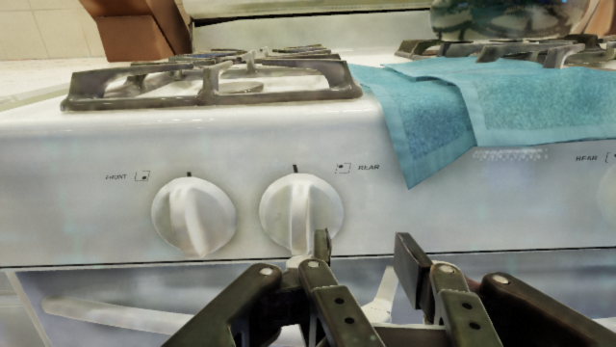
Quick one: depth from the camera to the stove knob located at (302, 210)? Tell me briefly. Around 192 millimetres.
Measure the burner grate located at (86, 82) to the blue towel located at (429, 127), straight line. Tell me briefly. 282 millimetres or so.
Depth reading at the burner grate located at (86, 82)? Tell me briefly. Roughly 265 millimetres.
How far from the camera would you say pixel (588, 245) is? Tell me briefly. 228 millimetres, roughly.
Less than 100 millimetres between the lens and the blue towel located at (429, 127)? nope
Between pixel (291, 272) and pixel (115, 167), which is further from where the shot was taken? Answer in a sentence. Pixel (115, 167) is deeper.
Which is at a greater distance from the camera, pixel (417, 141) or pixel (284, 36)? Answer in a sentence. Pixel (284, 36) lies farther out.
